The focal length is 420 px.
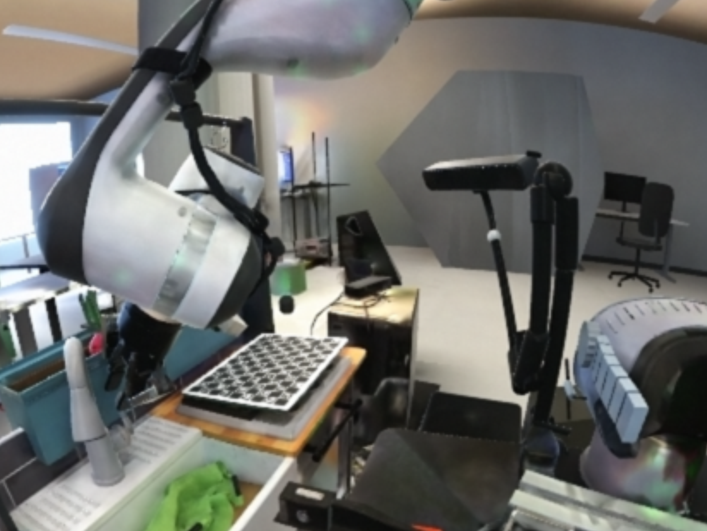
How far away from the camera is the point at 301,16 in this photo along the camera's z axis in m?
0.244

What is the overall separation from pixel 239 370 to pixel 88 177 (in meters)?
0.531

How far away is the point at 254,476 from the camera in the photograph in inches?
22.49

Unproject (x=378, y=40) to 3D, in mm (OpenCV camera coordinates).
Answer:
(22, -160, 271)

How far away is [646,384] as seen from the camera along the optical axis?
0.625 ft

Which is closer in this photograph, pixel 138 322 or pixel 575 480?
pixel 575 480

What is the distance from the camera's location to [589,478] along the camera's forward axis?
0.283 meters

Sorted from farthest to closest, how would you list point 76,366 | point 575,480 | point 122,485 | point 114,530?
point 122,485, point 114,530, point 76,366, point 575,480

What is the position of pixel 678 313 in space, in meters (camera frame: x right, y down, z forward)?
(0.232, 0.024, 0.236)

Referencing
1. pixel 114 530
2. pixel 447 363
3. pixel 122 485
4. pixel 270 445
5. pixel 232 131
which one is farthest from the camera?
pixel 447 363

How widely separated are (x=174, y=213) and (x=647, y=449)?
0.387 m

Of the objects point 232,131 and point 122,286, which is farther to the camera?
point 232,131

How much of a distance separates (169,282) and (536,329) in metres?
0.292

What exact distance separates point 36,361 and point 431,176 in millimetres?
588

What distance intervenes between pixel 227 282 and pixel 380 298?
51.94 inches

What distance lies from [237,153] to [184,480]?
2.128ft

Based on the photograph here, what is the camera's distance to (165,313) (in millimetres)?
296

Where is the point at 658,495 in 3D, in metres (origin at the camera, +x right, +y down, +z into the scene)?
(0.240, 0.157, 0.227)

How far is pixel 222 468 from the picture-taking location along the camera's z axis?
58.1cm

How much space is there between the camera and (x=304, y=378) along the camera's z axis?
0.669m

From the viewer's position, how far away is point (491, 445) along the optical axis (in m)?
0.347

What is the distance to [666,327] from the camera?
221mm

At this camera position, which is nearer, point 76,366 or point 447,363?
point 76,366
